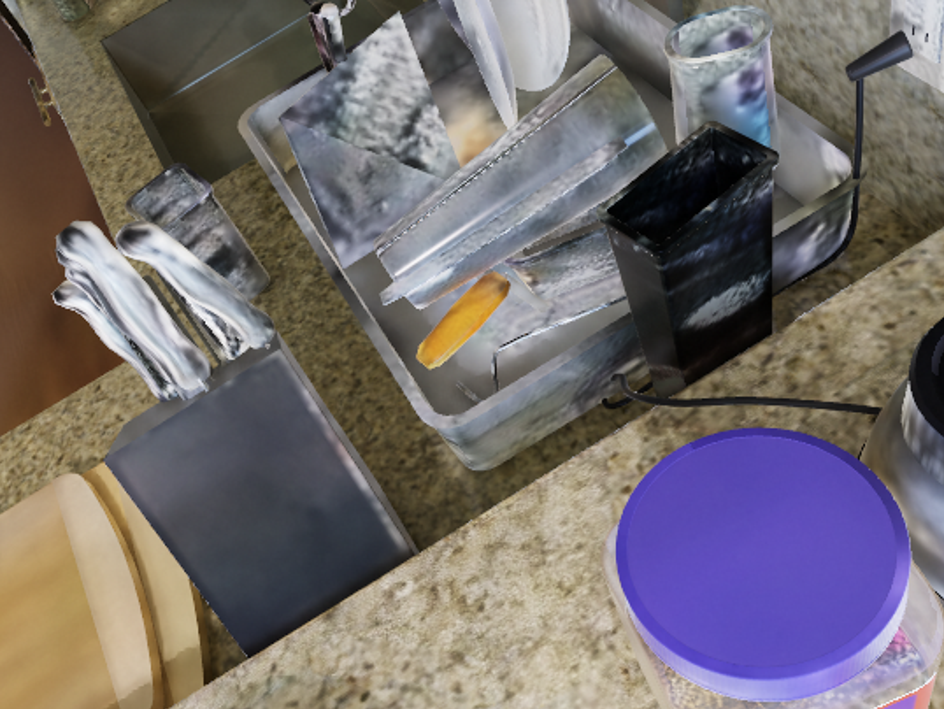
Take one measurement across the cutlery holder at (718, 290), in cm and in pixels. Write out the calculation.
True span ≈ 10.6 cm
Opposite edges: (621, 282), (773, 231)
Span in pixels = √((773 − 621)² + (282 − 231)²) = 160 px
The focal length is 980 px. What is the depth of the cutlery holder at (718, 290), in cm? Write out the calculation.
Distance = focal length × true span / span in pixels = 980 × 10.6 / 160 = 64.9 cm
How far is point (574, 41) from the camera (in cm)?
108.7
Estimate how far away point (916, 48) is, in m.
0.679
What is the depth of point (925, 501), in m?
0.494
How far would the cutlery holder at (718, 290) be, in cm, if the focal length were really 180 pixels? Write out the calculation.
Distance = focal length × true span / span in pixels = 180 × 10.6 / 160 = 11.9 cm
